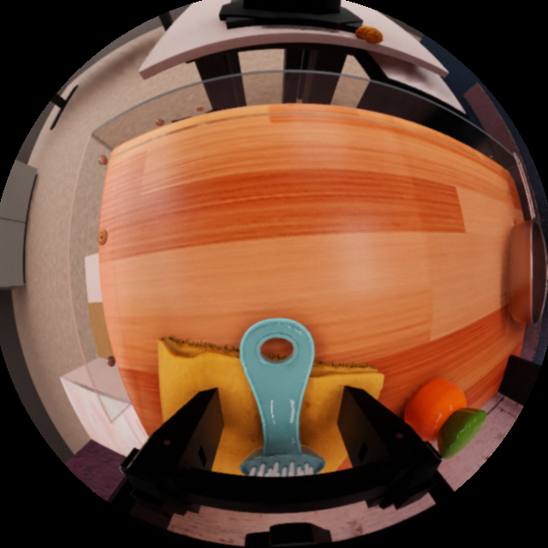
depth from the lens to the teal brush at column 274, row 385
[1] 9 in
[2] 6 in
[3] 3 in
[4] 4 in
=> [3] 3 in
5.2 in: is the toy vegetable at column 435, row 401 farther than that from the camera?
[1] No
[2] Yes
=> [1] No
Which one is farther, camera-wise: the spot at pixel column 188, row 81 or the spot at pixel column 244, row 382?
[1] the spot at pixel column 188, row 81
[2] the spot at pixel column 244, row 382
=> [1] the spot at pixel column 188, row 81
